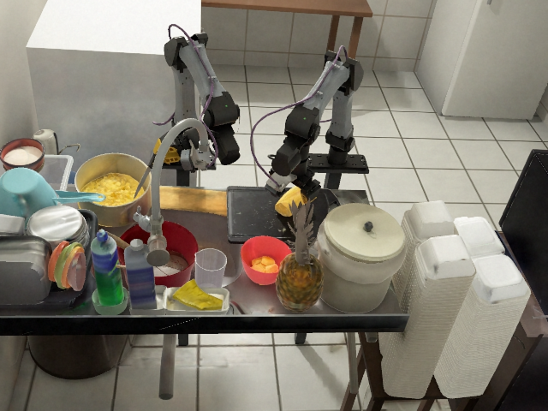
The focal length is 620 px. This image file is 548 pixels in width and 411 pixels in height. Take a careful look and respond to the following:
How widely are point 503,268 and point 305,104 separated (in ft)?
2.182

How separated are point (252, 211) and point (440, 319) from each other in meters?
0.610

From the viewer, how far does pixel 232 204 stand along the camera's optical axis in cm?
185.2

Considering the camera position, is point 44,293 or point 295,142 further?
point 295,142

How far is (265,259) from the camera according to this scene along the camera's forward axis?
5.521 feet

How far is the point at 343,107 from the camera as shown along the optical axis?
181.6 centimetres

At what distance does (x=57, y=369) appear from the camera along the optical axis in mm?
2441

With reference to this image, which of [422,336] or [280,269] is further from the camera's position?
[422,336]

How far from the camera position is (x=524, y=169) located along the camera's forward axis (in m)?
1.825

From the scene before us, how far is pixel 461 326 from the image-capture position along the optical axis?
1.714 m

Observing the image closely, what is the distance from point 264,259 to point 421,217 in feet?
1.409

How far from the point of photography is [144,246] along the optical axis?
4.688 ft

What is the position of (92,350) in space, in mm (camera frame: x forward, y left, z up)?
(2391, 694, -557)

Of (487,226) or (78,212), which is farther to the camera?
(487,226)

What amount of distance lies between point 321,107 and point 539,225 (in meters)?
0.701

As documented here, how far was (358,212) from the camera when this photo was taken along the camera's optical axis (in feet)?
5.155

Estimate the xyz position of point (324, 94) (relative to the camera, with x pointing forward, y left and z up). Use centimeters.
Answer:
(161.6, -13.0, 28.7)
